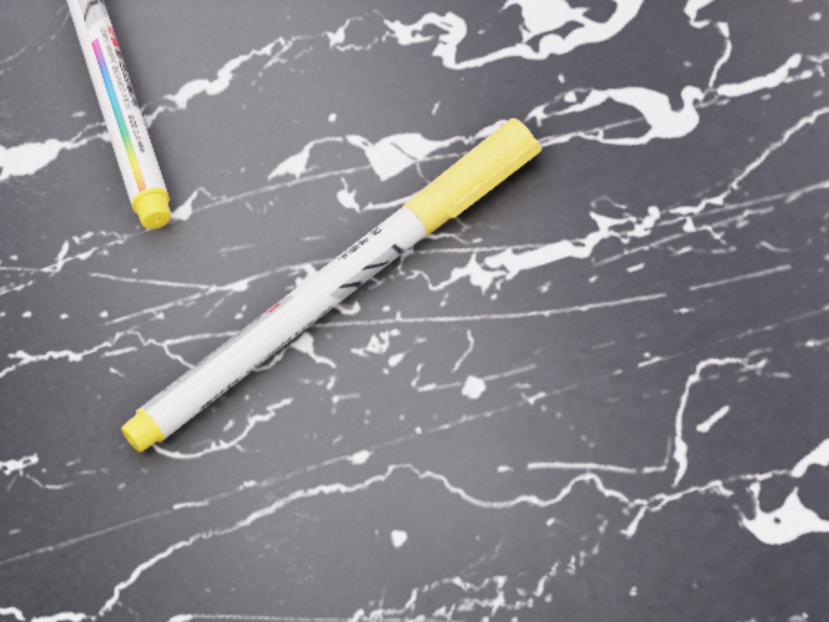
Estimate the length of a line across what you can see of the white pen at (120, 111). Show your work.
Real span ≈ 1.1 cm
Opposite edges: (103, 117), (138, 105)
Span in pixels = sqrt((138 - 103)^2 + (117 - 105)^2) = 37 px
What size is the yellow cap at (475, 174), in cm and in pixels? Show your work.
Real span ≈ 4.0 cm
Opposite edges: (419, 219), (530, 131)
Span in pixels = sqrt((530 - 419)^2 + (219 - 131)^2) = 142 px
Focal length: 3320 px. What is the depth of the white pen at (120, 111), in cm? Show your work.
Distance from the camera = focal length * real span / span in pixels = 3320 * 1.1 / 37 = 98.7 cm
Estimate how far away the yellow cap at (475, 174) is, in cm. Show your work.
Distance from the camera = focal length * real span / span in pixels = 3320 * 4.0 / 142 = 93.5 cm
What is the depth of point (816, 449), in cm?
87.1
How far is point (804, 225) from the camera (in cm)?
90.6
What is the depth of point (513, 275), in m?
0.91
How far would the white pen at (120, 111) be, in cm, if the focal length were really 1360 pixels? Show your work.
Distance from the camera = focal length * real span / span in pixels = 1360 * 1.1 / 37 = 40.4 cm
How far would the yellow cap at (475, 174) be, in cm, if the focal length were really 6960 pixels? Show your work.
Distance from the camera = focal length * real span / span in pixels = 6960 * 4.0 / 142 = 196.1 cm
